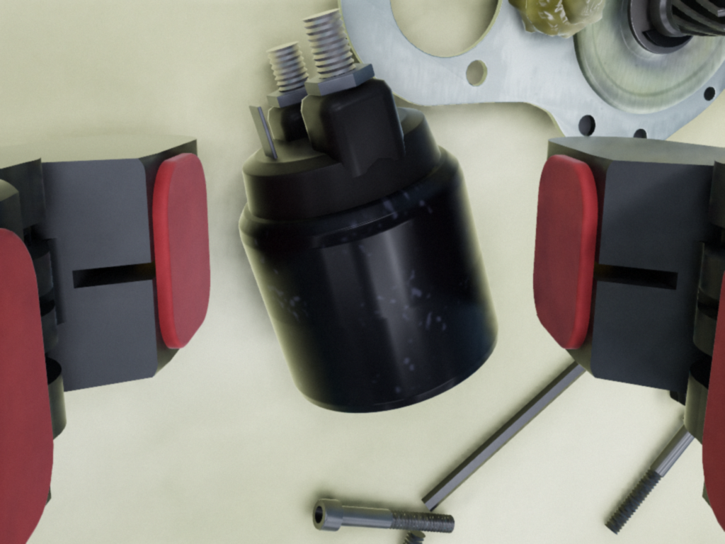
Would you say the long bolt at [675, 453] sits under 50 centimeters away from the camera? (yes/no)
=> yes
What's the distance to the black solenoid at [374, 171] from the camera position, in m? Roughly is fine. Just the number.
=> 0.15
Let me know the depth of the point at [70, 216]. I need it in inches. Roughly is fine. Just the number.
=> 5
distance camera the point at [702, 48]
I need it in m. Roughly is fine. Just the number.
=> 0.21
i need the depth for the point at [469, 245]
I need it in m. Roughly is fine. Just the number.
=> 0.17
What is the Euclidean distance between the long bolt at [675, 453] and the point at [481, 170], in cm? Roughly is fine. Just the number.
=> 13
